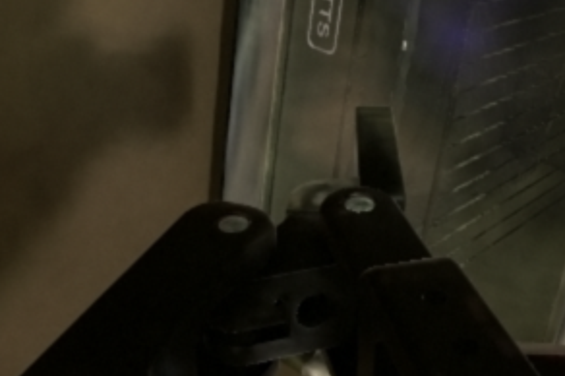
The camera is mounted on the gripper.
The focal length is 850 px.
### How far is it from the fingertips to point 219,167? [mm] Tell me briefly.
The distance from the fingertips to point 219,167 is 391 mm.

